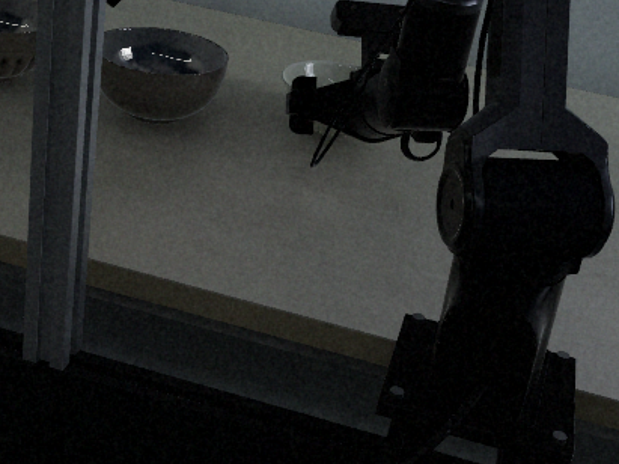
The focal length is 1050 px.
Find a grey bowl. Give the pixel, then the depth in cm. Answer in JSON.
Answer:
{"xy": [133, 65], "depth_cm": 113.4}

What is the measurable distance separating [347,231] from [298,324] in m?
0.15

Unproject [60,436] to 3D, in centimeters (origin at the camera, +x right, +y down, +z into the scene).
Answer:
(-15.3, 12.5, 65.1)

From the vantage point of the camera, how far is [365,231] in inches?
37.37

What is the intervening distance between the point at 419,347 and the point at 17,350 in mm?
280

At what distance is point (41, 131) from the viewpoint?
63.8 cm

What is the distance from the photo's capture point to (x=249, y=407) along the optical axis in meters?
0.71

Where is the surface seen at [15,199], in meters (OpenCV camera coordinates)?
(-0.253, -0.028, 0.902)

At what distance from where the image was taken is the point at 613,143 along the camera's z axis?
1.24 m

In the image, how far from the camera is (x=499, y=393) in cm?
65.4

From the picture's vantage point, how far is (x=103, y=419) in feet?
2.20

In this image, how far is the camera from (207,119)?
1117 mm

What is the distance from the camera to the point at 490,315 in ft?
2.08

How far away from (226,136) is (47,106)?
18.27 inches
